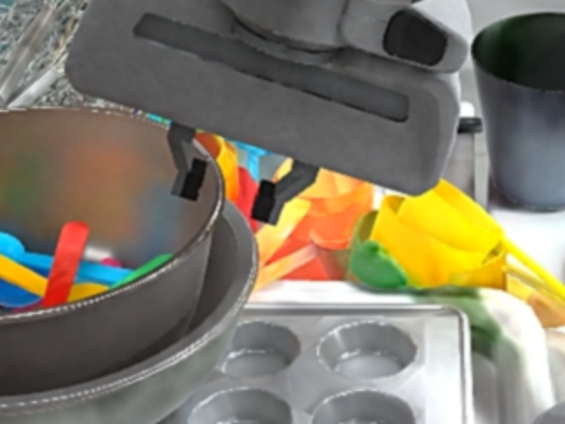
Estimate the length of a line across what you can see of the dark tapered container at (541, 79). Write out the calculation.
Actual size ≈ 15.3 cm
Edge pixels: (557, 12), (557, 207)
Size in the image = 207 - 12 = 195 px
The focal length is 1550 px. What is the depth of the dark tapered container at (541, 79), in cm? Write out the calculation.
Depth = focal length × actual size / size in the image = 1550 × 15.3 / 195 = 121.6 cm
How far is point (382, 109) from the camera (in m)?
0.777
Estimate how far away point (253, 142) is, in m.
0.790
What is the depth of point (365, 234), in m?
1.055
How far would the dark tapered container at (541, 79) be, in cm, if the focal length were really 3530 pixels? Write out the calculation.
Depth = focal length × actual size / size in the image = 3530 × 15.3 / 195 = 277.0 cm
